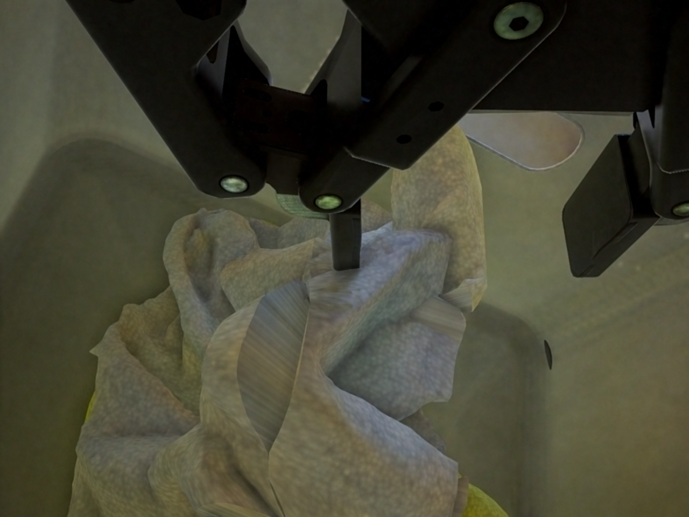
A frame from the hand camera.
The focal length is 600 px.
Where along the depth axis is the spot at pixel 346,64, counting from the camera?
0.111 m

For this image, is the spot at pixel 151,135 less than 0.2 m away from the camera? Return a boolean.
false

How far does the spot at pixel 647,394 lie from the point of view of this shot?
0.277 m

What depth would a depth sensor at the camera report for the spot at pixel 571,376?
0.320 m

